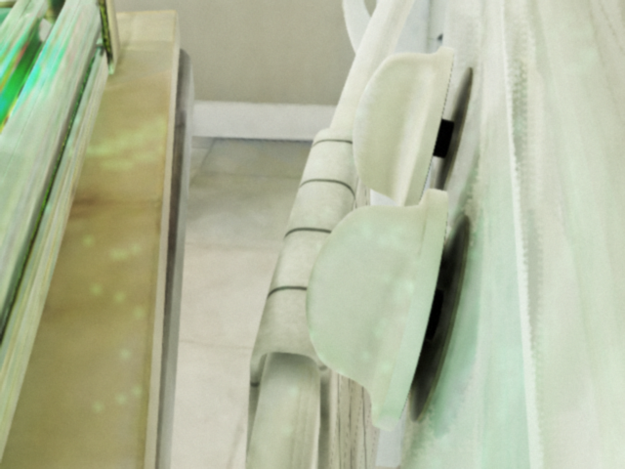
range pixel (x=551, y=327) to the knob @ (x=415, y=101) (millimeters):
161
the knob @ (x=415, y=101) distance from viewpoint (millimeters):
249
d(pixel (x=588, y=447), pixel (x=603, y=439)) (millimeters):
4
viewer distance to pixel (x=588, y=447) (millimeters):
72
